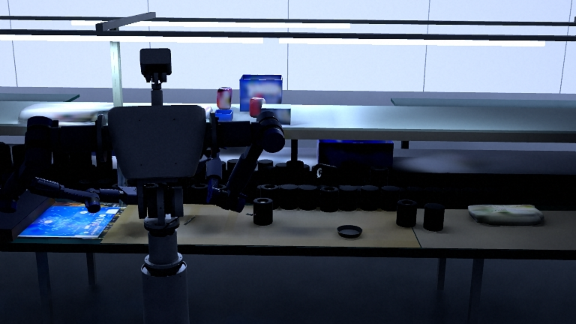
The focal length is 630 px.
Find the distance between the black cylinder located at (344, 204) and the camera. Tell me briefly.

Maybe 3.02 m.

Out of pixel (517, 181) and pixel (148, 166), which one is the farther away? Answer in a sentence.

Pixel (517, 181) is farther.

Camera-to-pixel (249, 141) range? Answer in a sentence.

I'd say 2.25 m.

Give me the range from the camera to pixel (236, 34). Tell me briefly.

Somewhere near 2.66 m.

